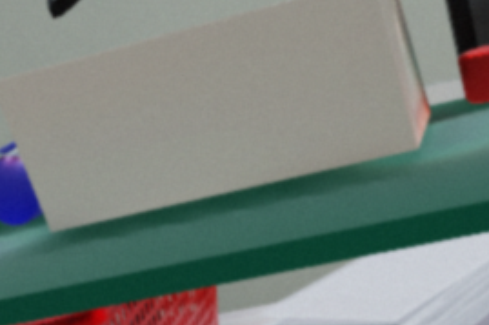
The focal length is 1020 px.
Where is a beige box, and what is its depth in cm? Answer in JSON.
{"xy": [99, 173], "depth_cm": 26.1}
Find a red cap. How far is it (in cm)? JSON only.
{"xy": [488, 69], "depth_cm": 29.4}
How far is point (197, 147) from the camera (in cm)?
25.5
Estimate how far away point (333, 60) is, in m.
0.242
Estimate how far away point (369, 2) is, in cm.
23.6
